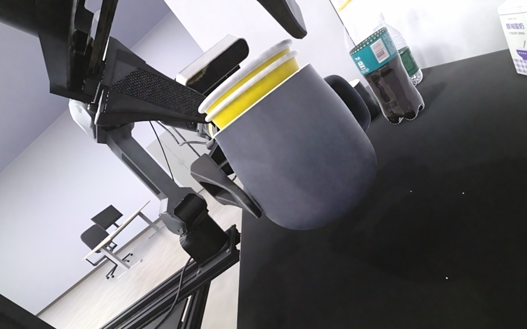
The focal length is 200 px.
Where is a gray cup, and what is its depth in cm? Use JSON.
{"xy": [321, 156], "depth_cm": 10.6}
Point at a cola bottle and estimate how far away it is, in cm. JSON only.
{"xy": [385, 83], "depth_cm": 34.9}
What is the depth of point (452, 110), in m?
0.318
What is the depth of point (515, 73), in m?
0.293
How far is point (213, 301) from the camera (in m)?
1.566
